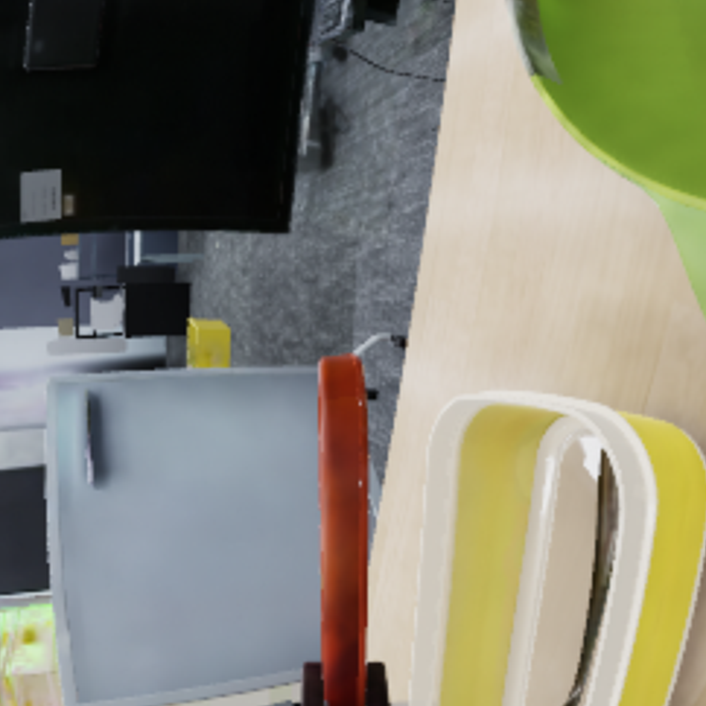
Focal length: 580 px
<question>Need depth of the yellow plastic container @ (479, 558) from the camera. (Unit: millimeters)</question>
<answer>264 millimeters.</answer>
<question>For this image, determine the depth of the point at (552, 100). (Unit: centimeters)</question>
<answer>15.7 centimeters.</answer>
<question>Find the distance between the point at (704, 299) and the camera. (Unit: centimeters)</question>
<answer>11.7 centimeters.</answer>
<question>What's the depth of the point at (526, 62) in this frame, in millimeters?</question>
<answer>166 millimeters.</answer>
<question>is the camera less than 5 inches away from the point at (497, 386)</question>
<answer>No.</answer>
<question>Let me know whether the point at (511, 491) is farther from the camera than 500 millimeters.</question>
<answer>No.</answer>
